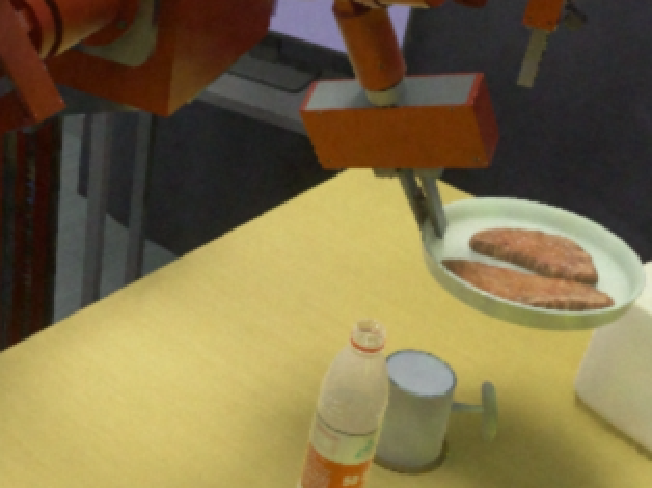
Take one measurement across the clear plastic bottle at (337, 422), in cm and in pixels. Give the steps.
Physical size ≈ 6.1 cm
Opposite edges: (313, 416), (379, 432)
Size in the image = sqrt((379 - 313)^2 + (432 - 416)^2) = 68 px
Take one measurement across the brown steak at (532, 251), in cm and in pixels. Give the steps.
Physical size ≈ 11.9 cm
Opposite edges: (471, 236), (595, 267)
Size in the image = sqrt((595 - 471)^2 + (267 - 236)^2) = 128 px
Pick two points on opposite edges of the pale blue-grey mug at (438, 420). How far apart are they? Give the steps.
Physical size ≈ 10.1 cm
Opposite edges: (434, 458), (445, 361)
Size in the image = sqrt((445 - 434)^2 + (458 - 361)^2) = 98 px
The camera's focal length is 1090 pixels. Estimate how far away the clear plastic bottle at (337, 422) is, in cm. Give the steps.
Depth = focal length * physical size / size in the image = 1090 * 6.1 / 68 = 97.8 cm
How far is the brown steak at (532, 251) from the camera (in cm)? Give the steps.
Depth = focal length * physical size / size in the image = 1090 * 11.9 / 128 = 101.3 cm
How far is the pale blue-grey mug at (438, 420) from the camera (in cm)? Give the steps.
Depth = focal length * physical size / size in the image = 1090 * 10.1 / 98 = 112.3 cm
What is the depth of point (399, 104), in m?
0.949
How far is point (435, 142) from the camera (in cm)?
96.2
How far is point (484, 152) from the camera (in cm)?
94.9
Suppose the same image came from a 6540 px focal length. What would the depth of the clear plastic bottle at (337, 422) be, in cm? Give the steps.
Depth = focal length * physical size / size in the image = 6540 * 6.1 / 68 = 586.7 cm
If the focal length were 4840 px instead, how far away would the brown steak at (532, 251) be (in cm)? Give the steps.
Depth = focal length * physical size / size in the image = 4840 * 11.9 / 128 = 450.0 cm
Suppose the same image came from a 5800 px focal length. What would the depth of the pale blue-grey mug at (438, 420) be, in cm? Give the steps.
Depth = focal length * physical size / size in the image = 5800 * 10.1 / 98 = 597.8 cm
